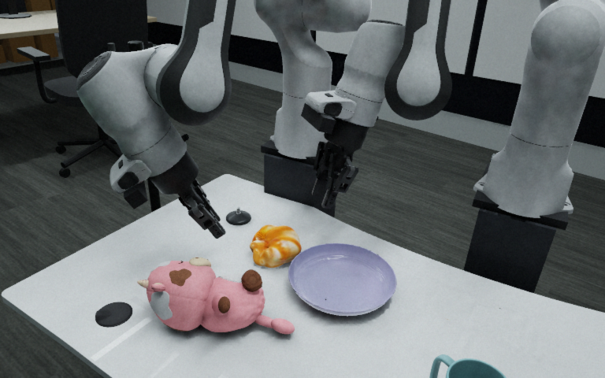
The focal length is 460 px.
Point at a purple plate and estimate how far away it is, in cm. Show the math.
Pixel: (353, 287)
Edge pixels: (289, 279), (396, 279)
Span in the image = 396 - 289 = 107 px
True span ≈ 19.5 cm
Depth = focal length × true span / span in the image = 460 × 19.5 / 107 = 83.8 cm
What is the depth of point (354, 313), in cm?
75.3
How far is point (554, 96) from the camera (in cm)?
78.0
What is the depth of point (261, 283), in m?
0.72
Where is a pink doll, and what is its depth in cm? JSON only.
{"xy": [177, 282], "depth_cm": 69.7}
